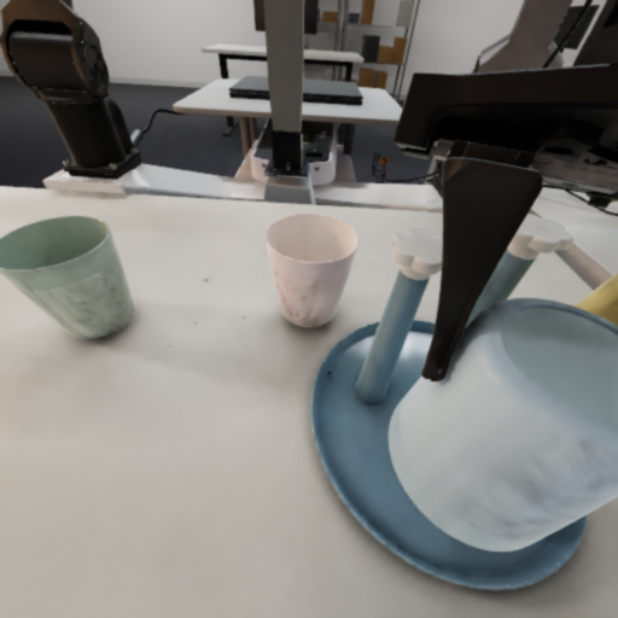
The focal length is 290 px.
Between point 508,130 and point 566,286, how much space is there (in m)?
0.35

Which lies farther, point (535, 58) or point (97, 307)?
point (535, 58)

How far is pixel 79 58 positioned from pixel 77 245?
28.6cm

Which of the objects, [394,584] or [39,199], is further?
[39,199]

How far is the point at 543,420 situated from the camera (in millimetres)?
74

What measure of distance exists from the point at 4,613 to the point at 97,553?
0.04m

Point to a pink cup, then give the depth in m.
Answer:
(299, 272), 0.218 m

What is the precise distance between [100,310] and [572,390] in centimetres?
28.8

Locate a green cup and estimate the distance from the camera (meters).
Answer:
(82, 250), 0.259 meters

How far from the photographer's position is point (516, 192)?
0.07 metres

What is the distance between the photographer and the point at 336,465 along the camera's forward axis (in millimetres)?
190

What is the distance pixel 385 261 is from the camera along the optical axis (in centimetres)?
36.1

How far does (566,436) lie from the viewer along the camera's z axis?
0.07m

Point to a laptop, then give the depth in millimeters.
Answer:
(332, 94), 690 millimeters

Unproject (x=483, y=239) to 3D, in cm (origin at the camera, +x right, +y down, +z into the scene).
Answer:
(4.8, -1.9, 8.0)

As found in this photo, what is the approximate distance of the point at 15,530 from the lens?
161 mm

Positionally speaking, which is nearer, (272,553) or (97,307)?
(272,553)

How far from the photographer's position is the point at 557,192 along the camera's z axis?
0.56 metres

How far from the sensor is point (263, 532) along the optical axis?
6.51 inches

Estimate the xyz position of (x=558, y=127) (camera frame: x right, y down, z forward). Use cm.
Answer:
(6.4, -4.7, 7.5)
